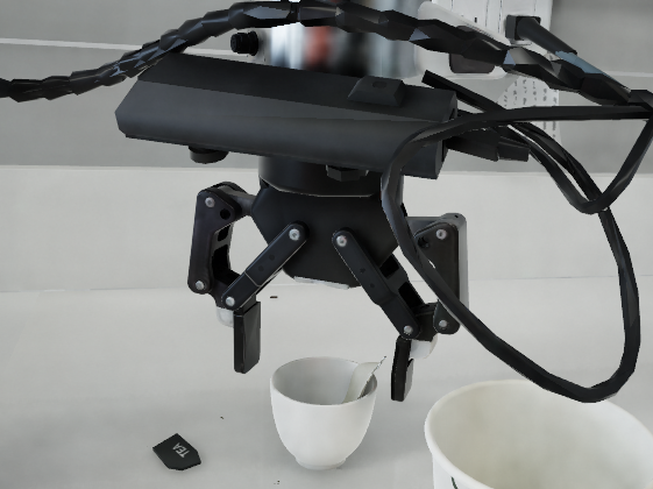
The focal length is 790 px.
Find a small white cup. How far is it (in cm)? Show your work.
Location: (305, 432)
Edges: (323, 356), (323, 470)
Size in pixels = 470 − 356 = 114 px
Actual size ≈ 6.8 cm
Distance from the camera = focal length × actual size ÷ size in pixels = 790 × 6.8 ÷ 114 = 47.1 cm
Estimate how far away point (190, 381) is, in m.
0.55
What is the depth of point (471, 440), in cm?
32.9
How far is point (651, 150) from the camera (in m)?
0.81
